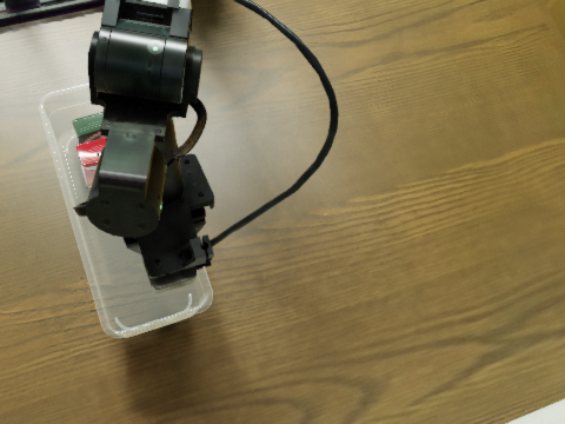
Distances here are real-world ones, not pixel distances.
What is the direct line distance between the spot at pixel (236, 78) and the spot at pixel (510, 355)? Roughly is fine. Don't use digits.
fifty-five centimetres
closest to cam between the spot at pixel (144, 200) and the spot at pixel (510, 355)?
the spot at pixel (144, 200)
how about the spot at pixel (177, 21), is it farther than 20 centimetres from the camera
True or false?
true
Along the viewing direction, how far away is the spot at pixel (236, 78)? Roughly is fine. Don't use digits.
one hundred two centimetres
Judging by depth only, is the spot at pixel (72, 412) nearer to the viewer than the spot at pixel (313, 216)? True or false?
true
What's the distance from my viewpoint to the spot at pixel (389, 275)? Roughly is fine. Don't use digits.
ninety-six centimetres
